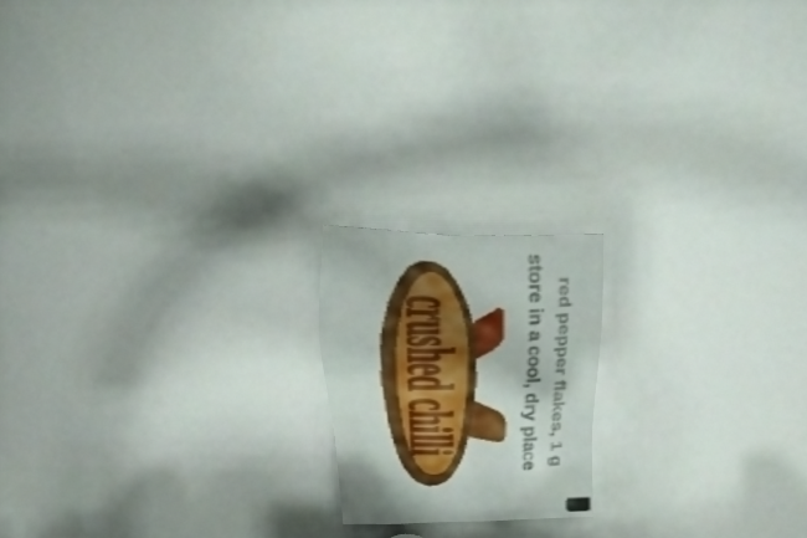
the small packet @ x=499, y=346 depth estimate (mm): 172
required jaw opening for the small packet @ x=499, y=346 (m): 0.051
